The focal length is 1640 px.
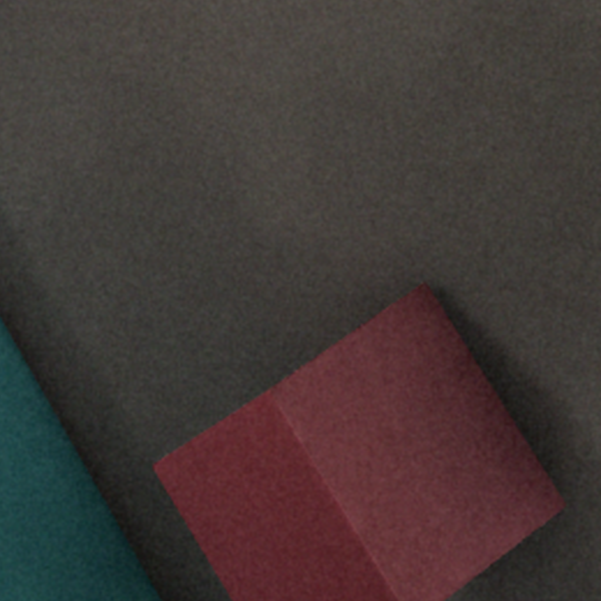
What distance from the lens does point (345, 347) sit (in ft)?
1.280

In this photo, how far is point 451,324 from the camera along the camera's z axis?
0.412 metres

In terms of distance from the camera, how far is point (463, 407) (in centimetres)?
40.3

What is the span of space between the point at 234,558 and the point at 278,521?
0.024 metres

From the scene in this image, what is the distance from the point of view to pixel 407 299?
40.7 centimetres

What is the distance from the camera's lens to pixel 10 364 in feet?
1.805

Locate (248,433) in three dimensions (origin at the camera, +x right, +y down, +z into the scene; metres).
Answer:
(-0.012, 0.031, 0.384)

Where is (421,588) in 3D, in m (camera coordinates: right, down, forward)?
(0.027, 0.064, 0.376)

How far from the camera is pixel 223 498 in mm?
401

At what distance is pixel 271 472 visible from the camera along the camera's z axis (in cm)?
38.4

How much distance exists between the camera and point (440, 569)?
0.381 m

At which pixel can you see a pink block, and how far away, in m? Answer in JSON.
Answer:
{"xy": [410, 505], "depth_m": 0.383}
